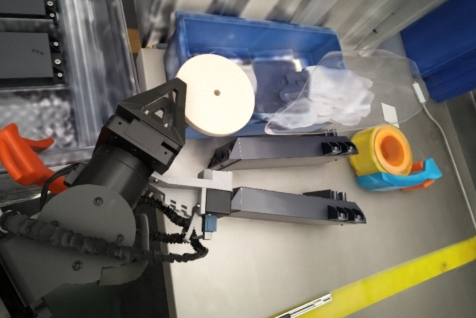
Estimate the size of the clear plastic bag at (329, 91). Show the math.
Actual size ≈ 21.3 cm
Edge pixels: (275, 97), (424, 82)
Size in pixels = √((424 - 275)² + (97 - 82)²) = 150 px
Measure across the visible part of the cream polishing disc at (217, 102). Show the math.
Actual size ≈ 10.1 cm
Edge pixels: (206, 54), (226, 135)
Size in pixels = √((226 - 206)² + (135 - 54)²) = 83 px
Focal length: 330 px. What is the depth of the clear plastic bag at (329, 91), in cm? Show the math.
Distance from the camera = focal length × actual size / size in pixels = 330 × 21.3 / 150 = 46.9 cm
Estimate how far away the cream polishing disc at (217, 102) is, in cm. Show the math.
Distance from the camera = focal length × actual size / size in pixels = 330 × 10.1 / 83 = 40.2 cm
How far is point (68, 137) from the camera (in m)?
0.546
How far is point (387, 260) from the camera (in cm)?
57.6
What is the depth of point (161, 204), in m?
0.347
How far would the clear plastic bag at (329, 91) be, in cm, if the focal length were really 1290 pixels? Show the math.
Distance from the camera = focal length × actual size / size in pixels = 1290 × 21.3 / 150 = 183.2 cm
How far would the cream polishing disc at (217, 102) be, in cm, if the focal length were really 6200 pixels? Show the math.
Distance from the camera = focal length × actual size / size in pixels = 6200 × 10.1 / 83 = 754.5 cm
